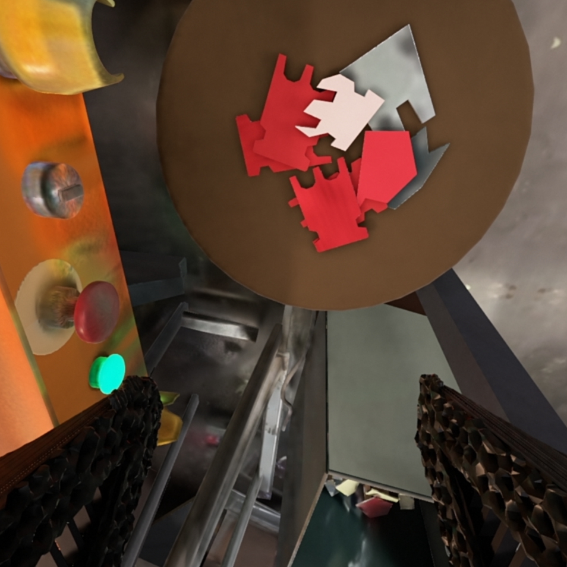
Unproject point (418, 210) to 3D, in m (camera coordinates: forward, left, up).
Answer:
(0.323, -0.122, 0.066)

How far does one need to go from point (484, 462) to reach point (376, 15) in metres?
0.302

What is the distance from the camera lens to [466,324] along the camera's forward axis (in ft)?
1.247

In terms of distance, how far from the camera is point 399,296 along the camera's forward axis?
0.367m

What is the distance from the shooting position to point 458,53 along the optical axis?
26.7 centimetres

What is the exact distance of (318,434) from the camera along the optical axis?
387mm

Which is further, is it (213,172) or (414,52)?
(213,172)

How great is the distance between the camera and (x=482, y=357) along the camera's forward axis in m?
0.332

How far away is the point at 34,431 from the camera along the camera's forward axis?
197 mm

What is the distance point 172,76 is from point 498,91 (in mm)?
257

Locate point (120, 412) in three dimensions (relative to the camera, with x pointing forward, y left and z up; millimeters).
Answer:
(77, 35, -28)

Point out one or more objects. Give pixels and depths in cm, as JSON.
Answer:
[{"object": "small pale pink component", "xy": [347, 118], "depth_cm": 28.5}, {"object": "red component", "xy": [322, 216], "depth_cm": 32.7}]

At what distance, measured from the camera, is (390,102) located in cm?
28.3

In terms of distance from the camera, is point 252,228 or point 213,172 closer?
point 213,172

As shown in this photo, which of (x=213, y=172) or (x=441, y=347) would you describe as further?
(x=441, y=347)

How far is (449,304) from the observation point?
0.417 m

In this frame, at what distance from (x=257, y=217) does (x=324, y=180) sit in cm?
7.2

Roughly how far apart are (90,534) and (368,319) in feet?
1.694
